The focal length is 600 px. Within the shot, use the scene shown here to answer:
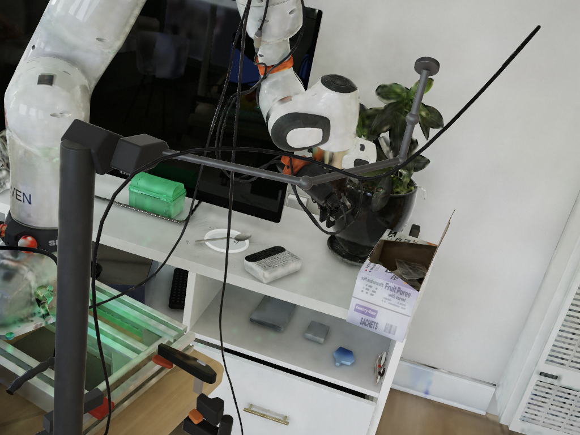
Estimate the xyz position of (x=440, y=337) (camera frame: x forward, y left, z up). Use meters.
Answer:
(2.009, -0.508, -0.404)

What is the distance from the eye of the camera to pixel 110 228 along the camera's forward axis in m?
1.558

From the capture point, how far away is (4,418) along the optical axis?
0.831m

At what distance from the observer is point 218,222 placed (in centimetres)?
169.2

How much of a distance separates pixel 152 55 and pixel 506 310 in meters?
1.333

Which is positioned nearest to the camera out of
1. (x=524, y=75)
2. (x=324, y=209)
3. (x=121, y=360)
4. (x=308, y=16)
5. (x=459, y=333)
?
(x=121, y=360)

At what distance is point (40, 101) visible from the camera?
29.81 inches

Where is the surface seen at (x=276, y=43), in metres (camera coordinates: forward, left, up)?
(1.089, 0.024, 0.319)

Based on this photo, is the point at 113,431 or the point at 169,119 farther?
the point at 169,119

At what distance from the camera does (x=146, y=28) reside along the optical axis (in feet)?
5.141

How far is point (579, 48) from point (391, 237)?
0.710 meters

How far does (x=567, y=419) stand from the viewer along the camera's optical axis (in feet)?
6.005

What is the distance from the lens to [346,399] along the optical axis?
1491mm

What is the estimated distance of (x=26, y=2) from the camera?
1.628 m

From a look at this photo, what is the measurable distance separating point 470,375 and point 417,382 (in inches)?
7.19

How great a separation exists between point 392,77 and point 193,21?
1.888 ft

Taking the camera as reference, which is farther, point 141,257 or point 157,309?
point 141,257
